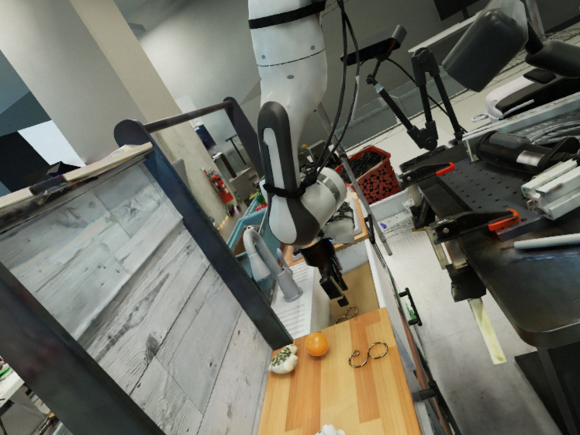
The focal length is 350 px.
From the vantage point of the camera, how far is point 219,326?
596 millimetres

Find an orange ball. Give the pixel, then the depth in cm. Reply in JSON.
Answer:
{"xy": [319, 346], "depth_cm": 61.9}

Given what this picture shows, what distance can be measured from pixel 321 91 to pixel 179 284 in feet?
1.237

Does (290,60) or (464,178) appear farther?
(464,178)

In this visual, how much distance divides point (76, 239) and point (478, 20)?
426 millimetres

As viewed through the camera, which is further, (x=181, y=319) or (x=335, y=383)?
(x=335, y=383)

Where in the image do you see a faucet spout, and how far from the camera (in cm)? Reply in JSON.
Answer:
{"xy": [250, 236], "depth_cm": 75.4}

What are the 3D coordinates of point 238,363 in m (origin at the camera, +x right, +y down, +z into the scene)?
(-0.088, 0.248, 0.597)

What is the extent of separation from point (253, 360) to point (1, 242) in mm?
444

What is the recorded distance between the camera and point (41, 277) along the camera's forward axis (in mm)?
344

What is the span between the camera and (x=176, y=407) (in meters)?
0.436

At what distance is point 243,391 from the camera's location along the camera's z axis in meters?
0.574

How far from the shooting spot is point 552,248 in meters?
0.403

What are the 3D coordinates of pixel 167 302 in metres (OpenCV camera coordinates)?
(-0.177, 0.122, 0.505)

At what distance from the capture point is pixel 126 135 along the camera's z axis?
0.577m

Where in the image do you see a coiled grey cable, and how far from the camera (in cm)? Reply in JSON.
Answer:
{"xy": [578, 122], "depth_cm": 55.4}

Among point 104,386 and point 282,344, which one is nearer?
point 104,386

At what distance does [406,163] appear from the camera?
2.151m

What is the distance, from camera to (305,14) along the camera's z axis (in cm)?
48.1

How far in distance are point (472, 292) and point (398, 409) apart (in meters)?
0.192
